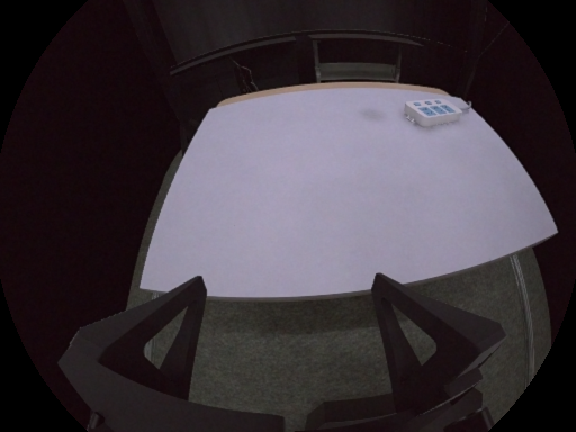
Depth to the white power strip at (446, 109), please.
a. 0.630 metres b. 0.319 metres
b
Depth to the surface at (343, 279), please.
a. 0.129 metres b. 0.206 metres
b
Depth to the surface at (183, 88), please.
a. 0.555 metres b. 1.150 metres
b
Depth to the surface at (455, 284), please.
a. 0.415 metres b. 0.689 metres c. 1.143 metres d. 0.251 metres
b
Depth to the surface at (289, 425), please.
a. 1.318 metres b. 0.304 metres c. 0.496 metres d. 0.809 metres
c
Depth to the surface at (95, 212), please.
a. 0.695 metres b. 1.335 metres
a
